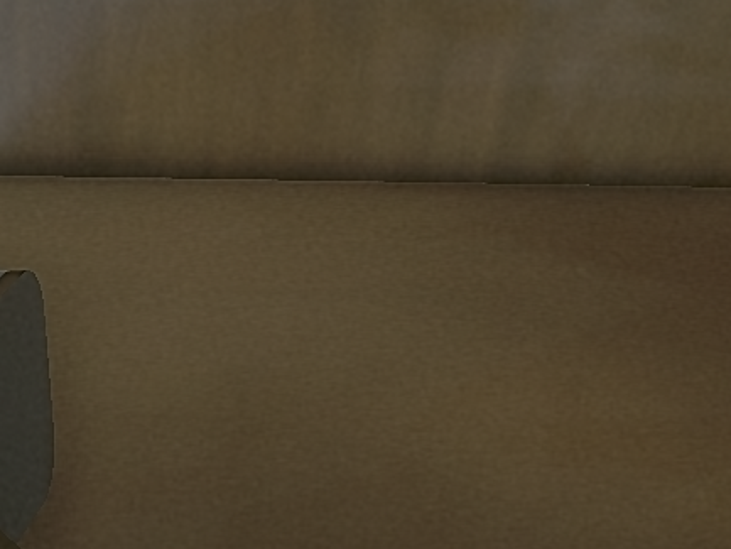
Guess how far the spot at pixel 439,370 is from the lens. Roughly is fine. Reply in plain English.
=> The depth is 0.19 metres.
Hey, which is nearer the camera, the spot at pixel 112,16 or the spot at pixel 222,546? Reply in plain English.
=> The spot at pixel 222,546, by the look of it.
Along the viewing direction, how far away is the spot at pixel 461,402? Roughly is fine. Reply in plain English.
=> Roughly 0.18 metres.
